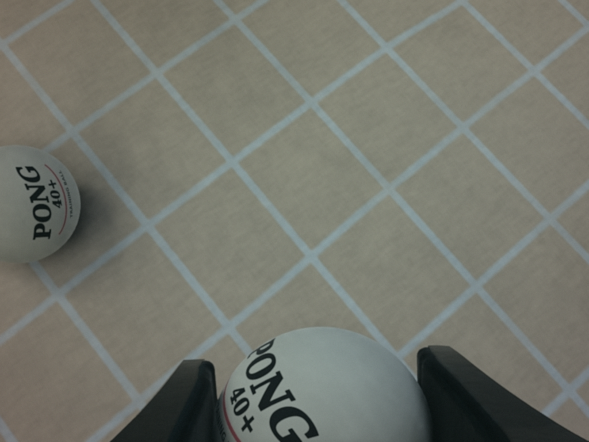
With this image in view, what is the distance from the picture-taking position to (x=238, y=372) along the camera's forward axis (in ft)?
0.371

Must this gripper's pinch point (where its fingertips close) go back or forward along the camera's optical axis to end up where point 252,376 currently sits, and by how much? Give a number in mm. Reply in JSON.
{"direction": "back", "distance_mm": 18}

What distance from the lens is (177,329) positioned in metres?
0.234

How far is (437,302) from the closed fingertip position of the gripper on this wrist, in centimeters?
12.4

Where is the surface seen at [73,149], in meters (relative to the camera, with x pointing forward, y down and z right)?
(0.250, -0.027, -0.084)

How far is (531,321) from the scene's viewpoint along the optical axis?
241mm

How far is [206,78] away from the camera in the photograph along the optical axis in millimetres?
260

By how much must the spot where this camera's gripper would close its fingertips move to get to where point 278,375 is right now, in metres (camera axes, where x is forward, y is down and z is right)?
(-0.021, -0.008, -0.007)

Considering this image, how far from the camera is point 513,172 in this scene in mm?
256

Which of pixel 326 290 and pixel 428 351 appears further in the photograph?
pixel 326 290

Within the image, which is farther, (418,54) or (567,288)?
(418,54)

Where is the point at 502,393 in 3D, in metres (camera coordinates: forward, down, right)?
(0.100, 0.027, 0.032)

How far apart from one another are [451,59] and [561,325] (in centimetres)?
11.4

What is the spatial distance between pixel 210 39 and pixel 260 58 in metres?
0.022

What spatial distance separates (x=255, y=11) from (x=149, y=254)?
109 mm

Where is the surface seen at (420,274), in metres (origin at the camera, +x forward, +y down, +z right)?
(0.243, 0.020, 0.047)

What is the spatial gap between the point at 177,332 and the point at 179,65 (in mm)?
106

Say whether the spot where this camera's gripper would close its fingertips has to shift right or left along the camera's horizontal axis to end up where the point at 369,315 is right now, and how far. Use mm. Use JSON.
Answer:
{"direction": "right", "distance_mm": 23}

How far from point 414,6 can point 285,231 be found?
112mm

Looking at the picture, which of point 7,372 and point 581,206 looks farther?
point 581,206

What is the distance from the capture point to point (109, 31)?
0.263 meters

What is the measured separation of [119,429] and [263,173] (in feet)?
0.345

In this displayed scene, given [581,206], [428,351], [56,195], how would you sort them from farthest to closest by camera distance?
[581,206]
[56,195]
[428,351]

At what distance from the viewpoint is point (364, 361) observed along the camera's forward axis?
0.107 m

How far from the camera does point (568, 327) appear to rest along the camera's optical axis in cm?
24.1

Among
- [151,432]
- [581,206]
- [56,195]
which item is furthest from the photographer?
[581,206]

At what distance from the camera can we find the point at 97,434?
0.223 m
